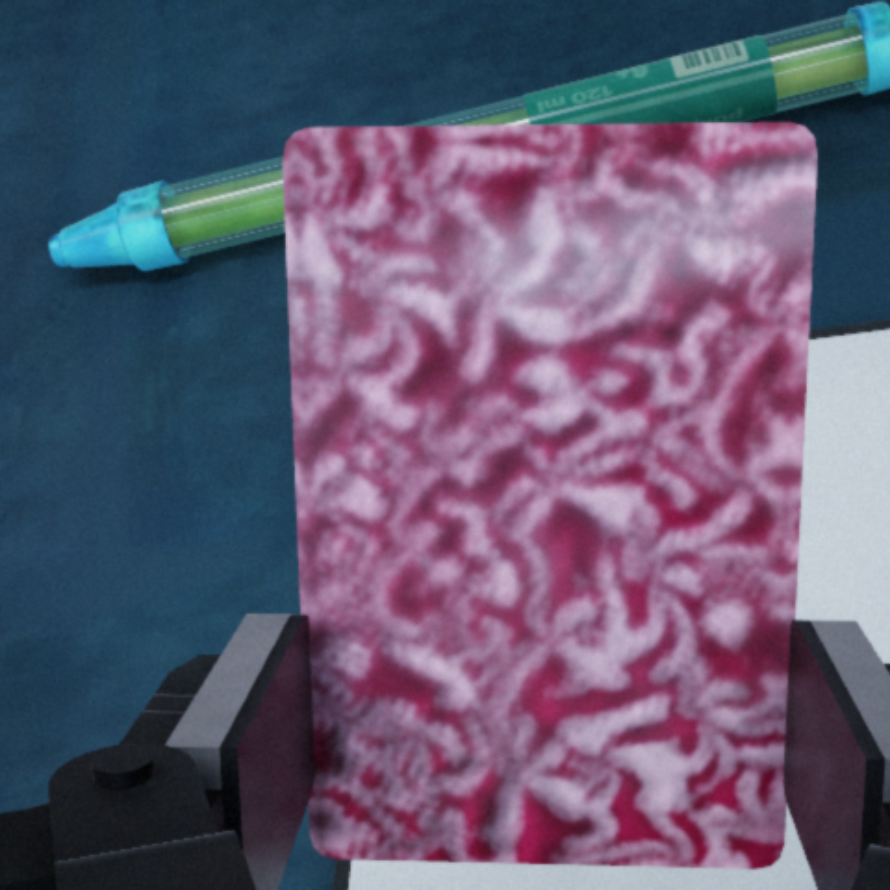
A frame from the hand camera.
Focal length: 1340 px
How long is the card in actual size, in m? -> 0.085
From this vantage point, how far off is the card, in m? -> 0.149
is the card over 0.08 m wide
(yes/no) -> no
